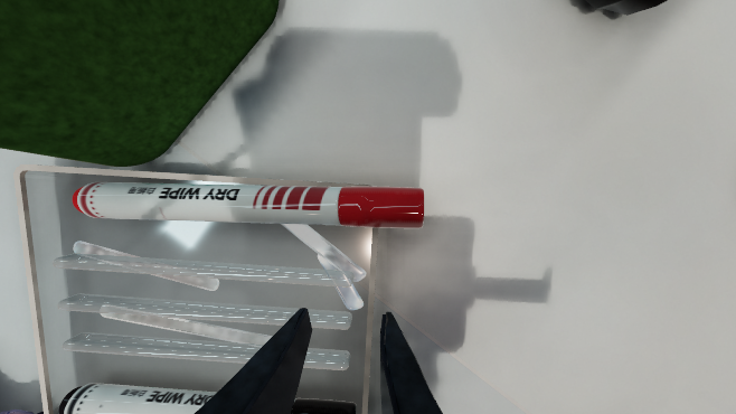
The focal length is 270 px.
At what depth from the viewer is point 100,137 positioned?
0.332 feet

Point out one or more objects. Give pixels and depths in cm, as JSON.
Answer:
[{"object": "black-capped marker", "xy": [175, 412], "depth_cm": 12.5}, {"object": "red marker", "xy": [408, 212], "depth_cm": 9.2}]

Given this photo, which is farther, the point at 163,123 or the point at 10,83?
the point at 163,123

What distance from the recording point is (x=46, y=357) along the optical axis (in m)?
0.131

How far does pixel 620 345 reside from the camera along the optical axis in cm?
12.4

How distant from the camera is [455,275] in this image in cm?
12.6

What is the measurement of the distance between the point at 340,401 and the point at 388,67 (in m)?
0.155

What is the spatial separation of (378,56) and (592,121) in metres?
0.096

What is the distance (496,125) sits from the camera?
4.58 inches

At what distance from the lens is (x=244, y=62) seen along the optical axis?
121 mm

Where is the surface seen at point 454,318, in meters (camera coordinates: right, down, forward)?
(0.043, 0.054, 0.128)

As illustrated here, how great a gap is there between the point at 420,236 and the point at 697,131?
0.415 feet

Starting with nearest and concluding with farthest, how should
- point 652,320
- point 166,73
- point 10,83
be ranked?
point 10,83 → point 166,73 → point 652,320

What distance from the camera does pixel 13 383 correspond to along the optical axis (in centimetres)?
14.9

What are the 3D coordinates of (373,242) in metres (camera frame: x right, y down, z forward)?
(0.003, 0.015, 0.111)

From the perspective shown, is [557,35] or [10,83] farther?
[557,35]

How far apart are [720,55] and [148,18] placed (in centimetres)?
21.3

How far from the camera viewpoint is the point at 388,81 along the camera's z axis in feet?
0.385
